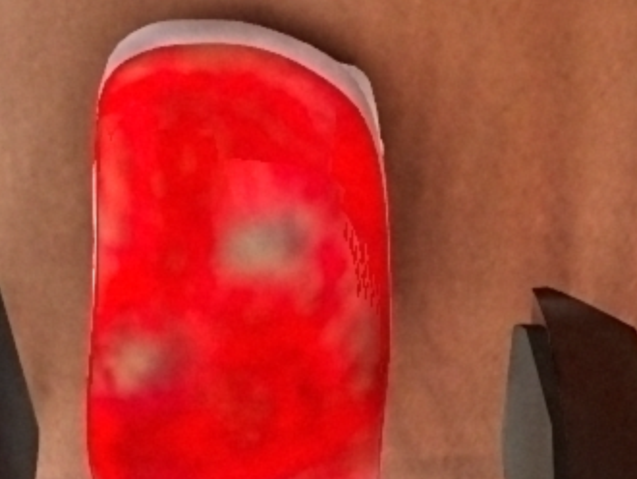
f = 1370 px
the surface at <377, 346> range from camera (millimetres): 127
the surface at <361, 478> distance from lens (millimetres): 136
the surface at <228, 277> depth (millimetres): 119
the surface at <537, 134> z distance from camera (millimetres): 142
the surface at <610, 379> depth (millimetres): 122
